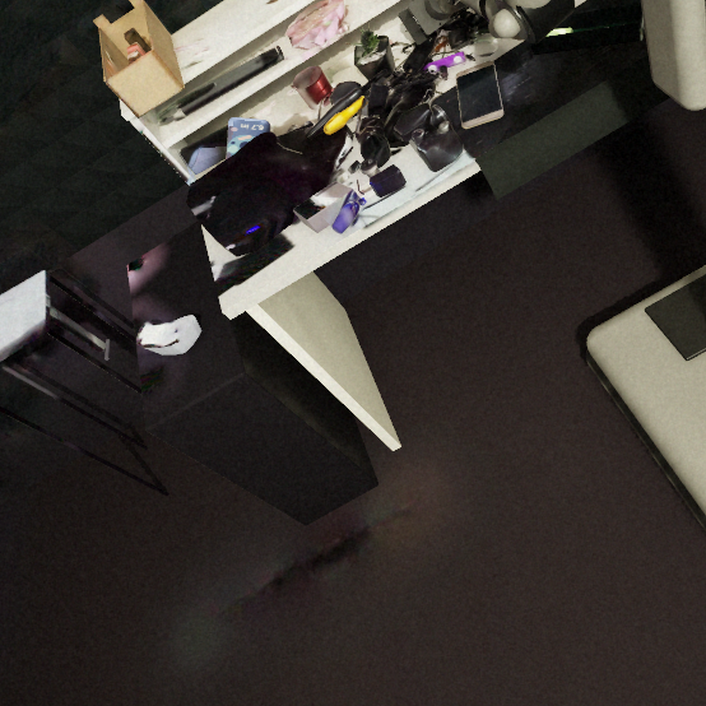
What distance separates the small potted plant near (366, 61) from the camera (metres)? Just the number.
1.25
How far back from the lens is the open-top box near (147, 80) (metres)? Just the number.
1.14
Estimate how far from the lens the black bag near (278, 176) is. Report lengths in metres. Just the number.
1.19
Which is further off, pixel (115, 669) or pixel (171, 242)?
pixel (115, 669)
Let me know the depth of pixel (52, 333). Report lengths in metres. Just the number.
1.45
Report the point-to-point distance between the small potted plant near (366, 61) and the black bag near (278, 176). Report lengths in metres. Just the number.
0.29
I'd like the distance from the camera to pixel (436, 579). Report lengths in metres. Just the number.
1.55
